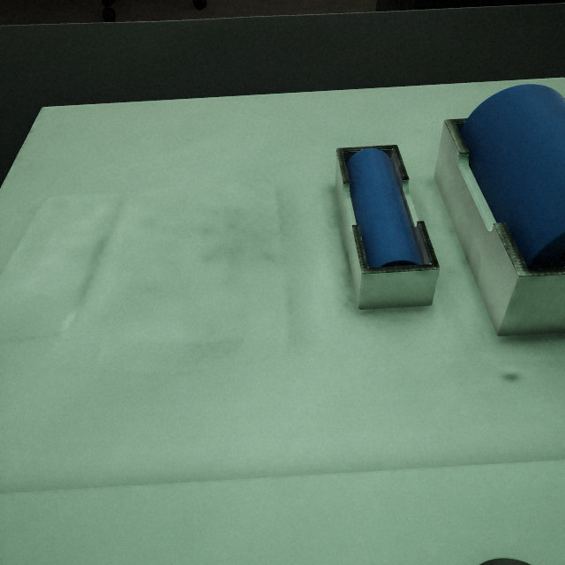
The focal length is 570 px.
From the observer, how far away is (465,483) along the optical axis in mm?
97

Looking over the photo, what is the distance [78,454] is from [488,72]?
22.2cm

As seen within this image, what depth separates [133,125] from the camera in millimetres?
213

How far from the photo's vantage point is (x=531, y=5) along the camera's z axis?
11.84 inches

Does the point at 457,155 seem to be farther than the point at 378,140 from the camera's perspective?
No

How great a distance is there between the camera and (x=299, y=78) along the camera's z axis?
248 millimetres

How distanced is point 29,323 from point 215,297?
0.05 metres

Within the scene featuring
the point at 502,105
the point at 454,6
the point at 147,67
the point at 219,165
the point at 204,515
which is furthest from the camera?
the point at 454,6

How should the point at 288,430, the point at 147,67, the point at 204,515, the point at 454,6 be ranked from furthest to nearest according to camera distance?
the point at 454,6 > the point at 147,67 > the point at 288,430 > the point at 204,515

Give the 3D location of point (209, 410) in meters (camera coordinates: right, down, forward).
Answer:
(-0.016, 0.028, 0.125)

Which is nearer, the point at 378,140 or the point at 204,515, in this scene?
the point at 204,515

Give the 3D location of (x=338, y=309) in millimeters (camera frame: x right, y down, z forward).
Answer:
(14, 7, 144)

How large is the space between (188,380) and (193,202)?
6.7cm

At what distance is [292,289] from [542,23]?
0.744ft

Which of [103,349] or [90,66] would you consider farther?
[90,66]

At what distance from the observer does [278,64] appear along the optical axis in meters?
0.26

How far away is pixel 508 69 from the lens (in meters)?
0.25

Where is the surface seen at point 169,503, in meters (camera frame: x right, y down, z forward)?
(-0.019, 0.038, 0.097)

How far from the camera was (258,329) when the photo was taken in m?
0.14

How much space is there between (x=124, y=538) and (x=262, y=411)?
4.0cm

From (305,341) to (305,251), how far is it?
3.2 cm

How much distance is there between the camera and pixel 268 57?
0.27 meters

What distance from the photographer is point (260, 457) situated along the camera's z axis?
11.7 cm
